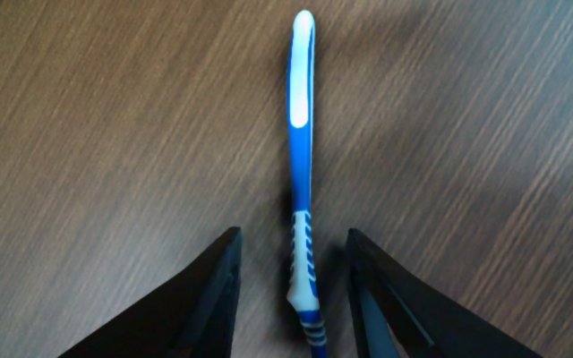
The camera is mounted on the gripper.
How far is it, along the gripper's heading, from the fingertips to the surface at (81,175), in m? roughly 0.030 m
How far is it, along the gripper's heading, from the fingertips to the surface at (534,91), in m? roughly 0.026 m
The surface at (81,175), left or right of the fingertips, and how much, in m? 0.098 m left
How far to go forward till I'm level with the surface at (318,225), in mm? roughly 8 mm
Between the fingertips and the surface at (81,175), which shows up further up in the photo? the surface at (81,175)
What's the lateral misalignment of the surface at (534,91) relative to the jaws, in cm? 9.1 cm right
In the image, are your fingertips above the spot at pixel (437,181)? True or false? false
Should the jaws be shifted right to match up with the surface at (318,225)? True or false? true
